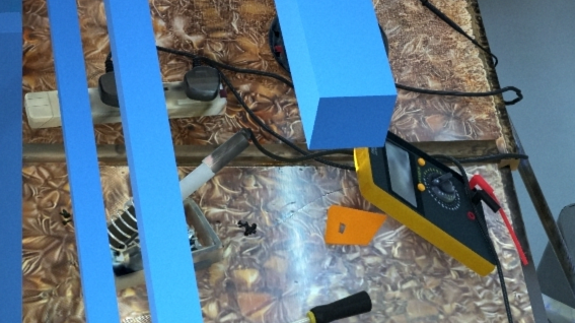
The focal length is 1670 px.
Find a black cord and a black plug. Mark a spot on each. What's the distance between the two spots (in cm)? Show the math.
Black cord: at (412, 89), depth ≈ 228.4 cm
Black plug: at (198, 82), depth ≈ 215.9 cm
Difference across the image ≈ 27.9 cm
Depth difference = 228.4 − 215.9 = 12.5 cm
Distance = √(difference across the image² + depth difference²) = √(27.9² + 12.5²) = 30.6 cm
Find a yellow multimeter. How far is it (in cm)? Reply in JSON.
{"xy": [402, 172], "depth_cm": 203.5}
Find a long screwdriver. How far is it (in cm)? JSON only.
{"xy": [358, 302], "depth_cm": 203.2}
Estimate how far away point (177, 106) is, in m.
2.161
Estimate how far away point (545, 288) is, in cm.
343.6
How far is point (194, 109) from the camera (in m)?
2.168
